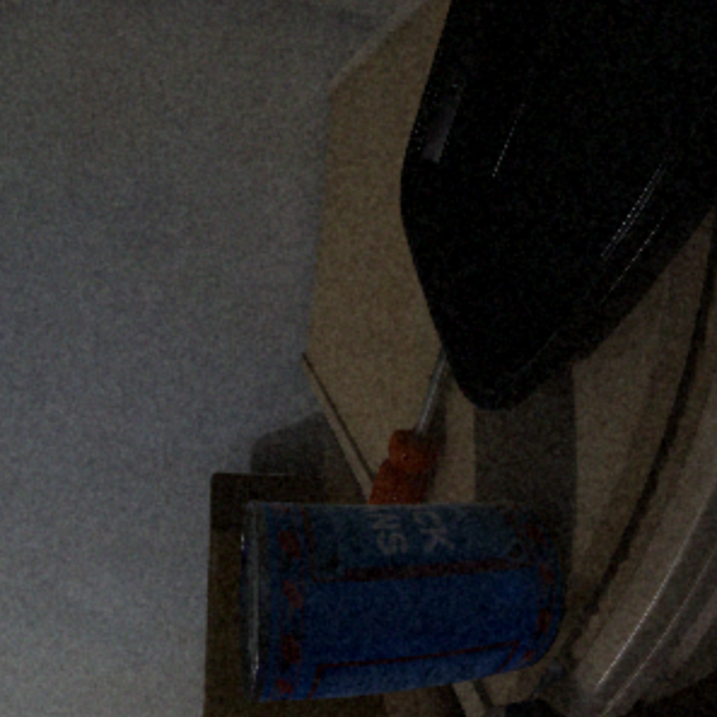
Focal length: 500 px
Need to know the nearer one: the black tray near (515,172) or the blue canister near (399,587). The blue canister.
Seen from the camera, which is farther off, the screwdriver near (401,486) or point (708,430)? The screwdriver near (401,486).
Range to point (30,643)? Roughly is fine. 80 cm.
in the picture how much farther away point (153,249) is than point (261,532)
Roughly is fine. 48 cm.
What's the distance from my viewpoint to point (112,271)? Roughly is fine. 62 cm.
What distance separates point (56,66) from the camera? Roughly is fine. 50 cm.
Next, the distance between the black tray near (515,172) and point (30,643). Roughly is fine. 123 cm.
